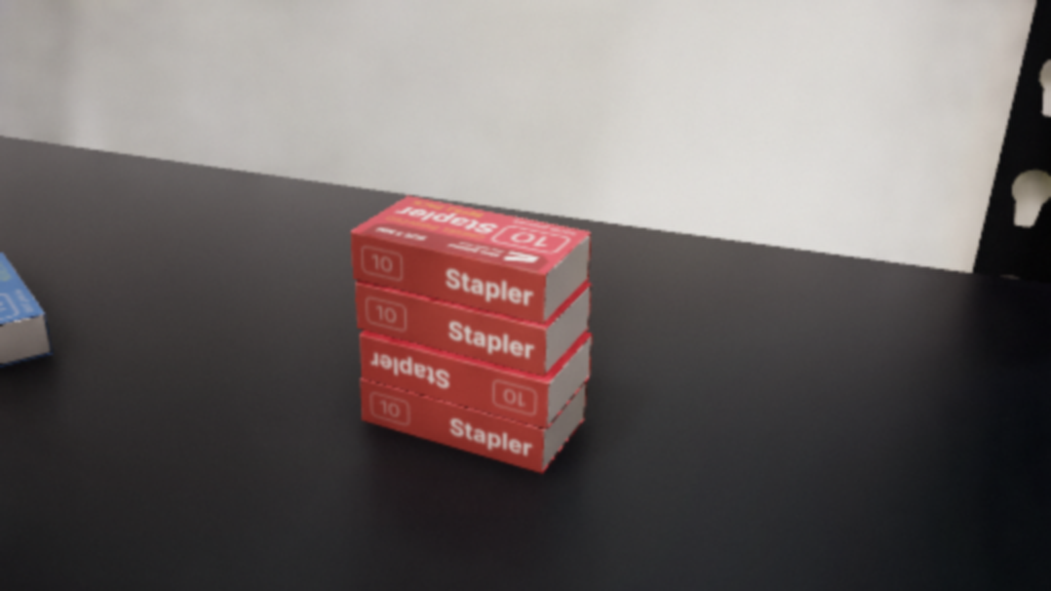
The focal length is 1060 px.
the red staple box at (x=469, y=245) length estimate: 57mm
